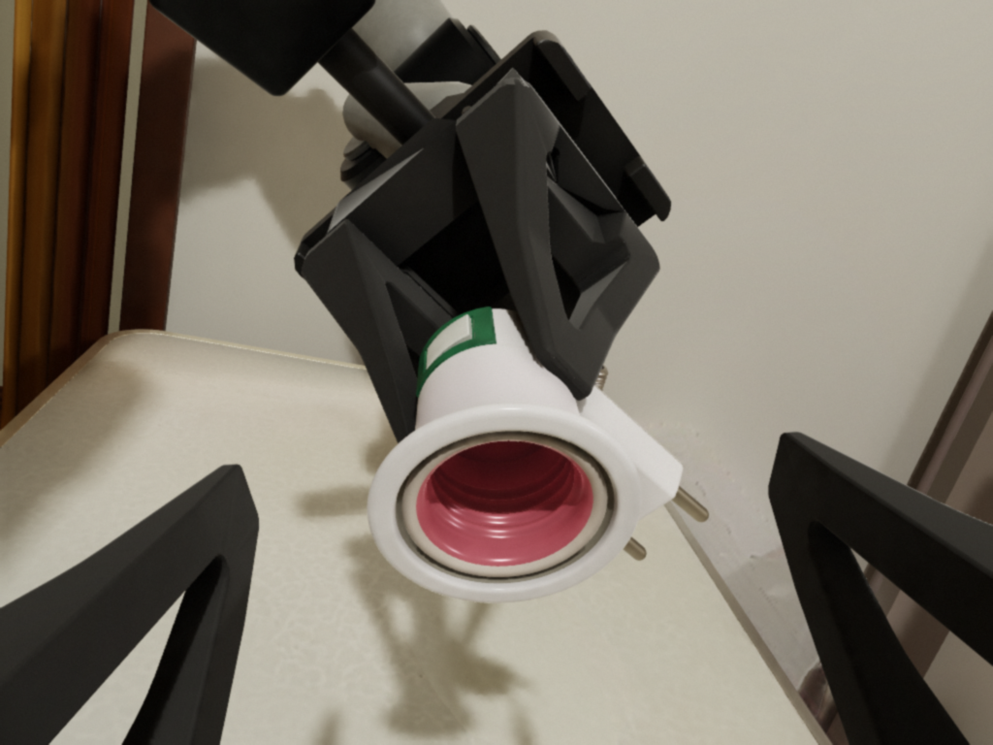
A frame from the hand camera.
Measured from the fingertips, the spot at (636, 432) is two inches away.
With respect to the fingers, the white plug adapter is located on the right.
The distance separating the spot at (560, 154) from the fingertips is four inches.
